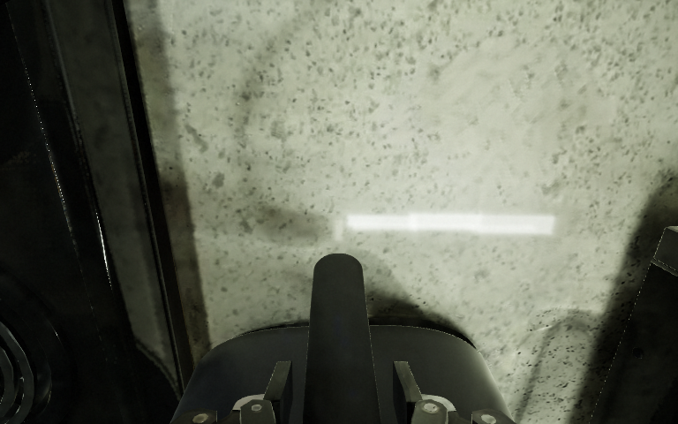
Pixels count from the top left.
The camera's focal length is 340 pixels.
* **farther target (pixel (33,131), pixel (623,164)):** pixel (623,164)
* **pixel (176,162) to pixel (33,131) straight line:** 77 millimeters
* **Euclidean distance pixel (327,104) to pixel (623,164):** 217 millimeters
* **pixel (450,194) depth value:** 251 millimeters
